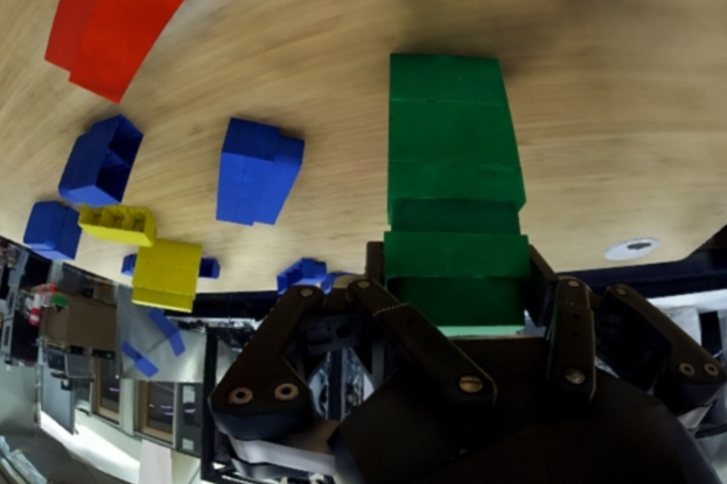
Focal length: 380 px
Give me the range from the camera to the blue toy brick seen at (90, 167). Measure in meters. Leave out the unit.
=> 0.213
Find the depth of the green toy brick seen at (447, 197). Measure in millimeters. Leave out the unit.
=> 160
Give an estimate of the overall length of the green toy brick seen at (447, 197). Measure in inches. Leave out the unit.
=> 2.5
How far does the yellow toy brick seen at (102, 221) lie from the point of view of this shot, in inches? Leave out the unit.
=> 14.4
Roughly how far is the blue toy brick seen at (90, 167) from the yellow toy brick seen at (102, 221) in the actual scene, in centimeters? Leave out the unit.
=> 19.9
